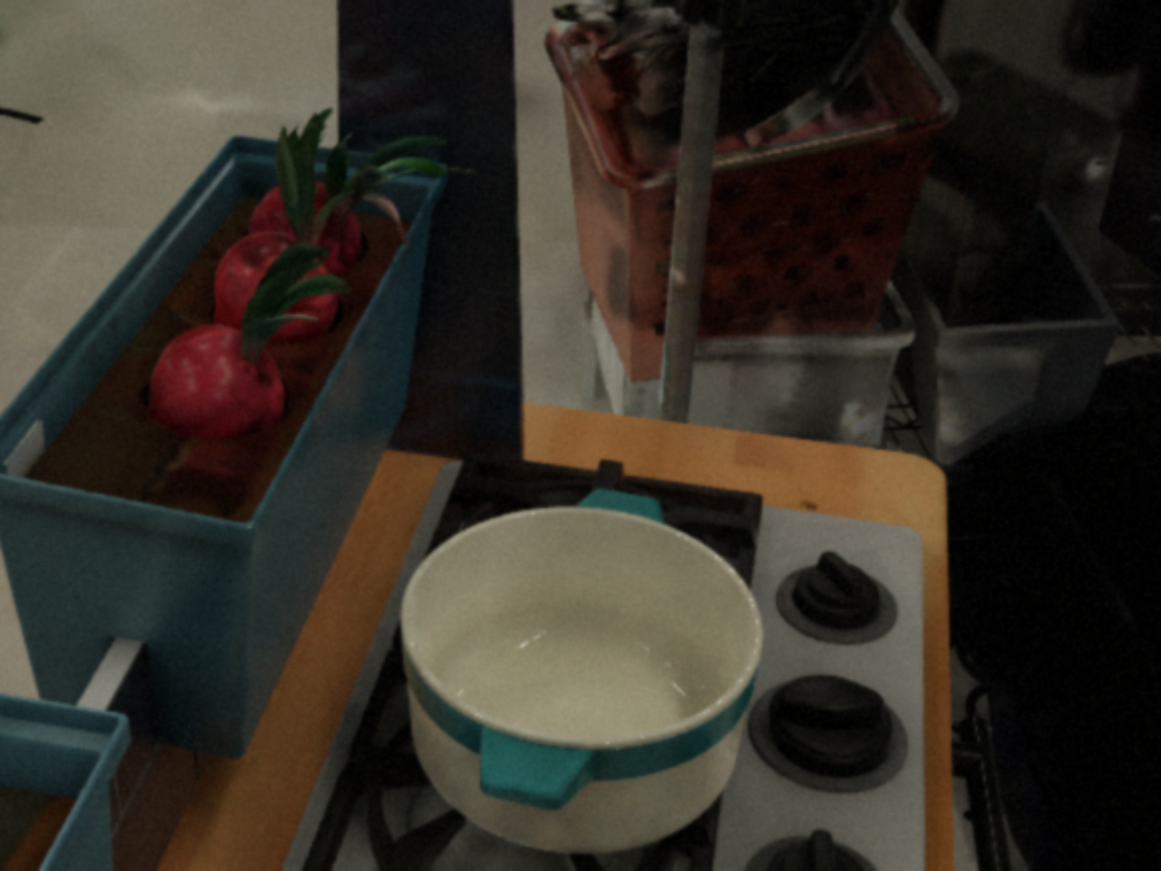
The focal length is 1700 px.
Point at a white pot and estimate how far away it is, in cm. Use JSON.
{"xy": [561, 692], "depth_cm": 63.5}
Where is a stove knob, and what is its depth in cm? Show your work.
Pixel: (857, 607)
Edges: (809, 568), (866, 625)
Size in the image = √((866 − 809)² + (625 − 568)²) = 81 px
True size ≈ 3.3 cm
Distance from the camera = focal length × true size / size in the image = 1700 × 3.3 / 81 = 69.3 cm
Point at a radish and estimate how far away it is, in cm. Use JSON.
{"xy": [220, 400], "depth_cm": 58.6}
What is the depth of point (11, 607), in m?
1.64
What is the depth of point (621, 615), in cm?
65.3
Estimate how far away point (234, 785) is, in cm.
65.3
